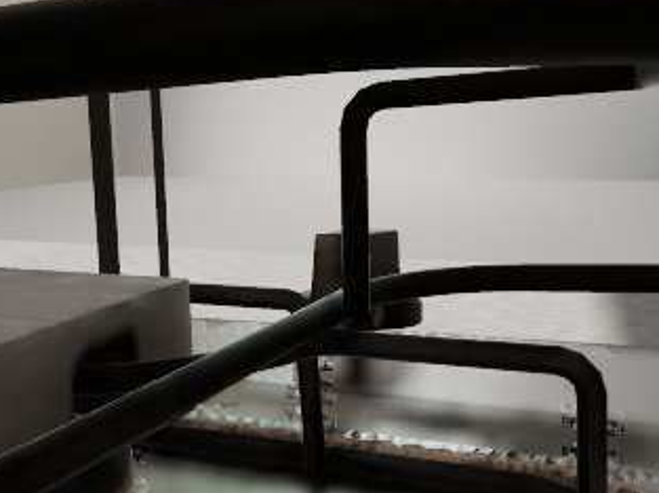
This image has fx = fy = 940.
The point at (114,279) is how far from the camera?
1: 284 mm 2: 503 mm 3: 160 mm 4: 891 mm

3

Let me know the depth of the point at (177,479).
1: 113 mm 2: 198 mm

2

Between the point at (207,287) and the point at (563,481), what's the distance?
1: 172 mm 2: 83 mm 3: 354 mm 4: 40 mm

2

Next: the point at (563,481) or the point at (542,70), which is closer to the camera?
1: the point at (542,70) 2: the point at (563,481)

1

what depth is the point at (632,371) at
1: 529 mm 2: 267 mm

2

